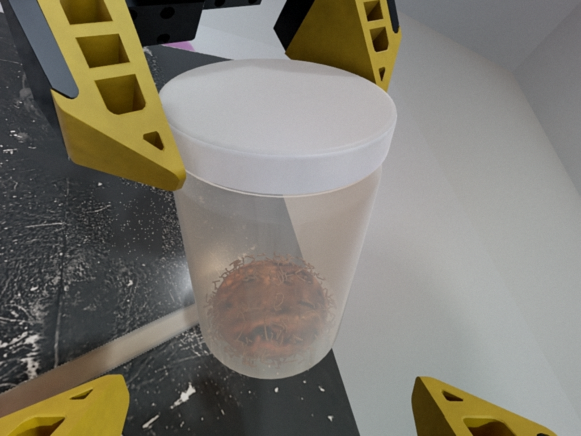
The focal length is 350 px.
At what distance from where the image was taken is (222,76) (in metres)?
0.143

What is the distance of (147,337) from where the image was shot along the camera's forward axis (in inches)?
10.98

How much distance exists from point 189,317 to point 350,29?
25.1 centimetres

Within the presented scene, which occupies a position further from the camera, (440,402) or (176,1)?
(176,1)

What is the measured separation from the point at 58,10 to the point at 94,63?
0.61 inches

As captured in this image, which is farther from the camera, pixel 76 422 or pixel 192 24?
pixel 192 24

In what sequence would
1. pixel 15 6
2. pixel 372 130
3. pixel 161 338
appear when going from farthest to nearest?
pixel 161 338
pixel 372 130
pixel 15 6

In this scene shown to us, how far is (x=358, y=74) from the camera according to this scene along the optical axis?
0.515ft

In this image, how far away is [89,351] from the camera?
0.259 m

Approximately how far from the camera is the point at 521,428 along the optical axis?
89mm

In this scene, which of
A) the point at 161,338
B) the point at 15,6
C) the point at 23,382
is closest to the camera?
the point at 15,6

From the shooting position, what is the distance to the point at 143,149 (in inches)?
3.93

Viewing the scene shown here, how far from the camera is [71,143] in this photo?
10.4 centimetres

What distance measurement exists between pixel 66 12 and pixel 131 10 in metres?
0.058

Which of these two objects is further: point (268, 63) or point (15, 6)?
point (268, 63)

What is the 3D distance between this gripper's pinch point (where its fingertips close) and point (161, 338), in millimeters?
195

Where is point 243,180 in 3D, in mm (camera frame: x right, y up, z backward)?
(-14, 11, -105)

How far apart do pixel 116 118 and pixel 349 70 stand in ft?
0.349

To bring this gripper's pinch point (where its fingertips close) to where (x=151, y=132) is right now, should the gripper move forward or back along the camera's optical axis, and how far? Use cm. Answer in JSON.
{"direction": "back", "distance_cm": 1.8}

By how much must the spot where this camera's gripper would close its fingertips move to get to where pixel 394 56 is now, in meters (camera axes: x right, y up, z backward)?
(0.054, 0.131, -0.039)

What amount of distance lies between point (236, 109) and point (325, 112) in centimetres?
3.1

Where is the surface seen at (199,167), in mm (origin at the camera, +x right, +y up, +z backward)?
(-29, 16, -110)

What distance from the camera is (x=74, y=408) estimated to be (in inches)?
3.79

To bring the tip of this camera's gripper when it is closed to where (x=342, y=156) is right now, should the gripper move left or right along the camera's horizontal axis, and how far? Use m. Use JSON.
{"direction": "right", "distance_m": 0.023}

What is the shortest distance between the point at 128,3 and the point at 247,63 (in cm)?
5.0

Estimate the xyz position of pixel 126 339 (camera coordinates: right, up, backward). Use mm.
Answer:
(-128, -95, -272)

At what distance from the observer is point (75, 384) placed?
0.244m
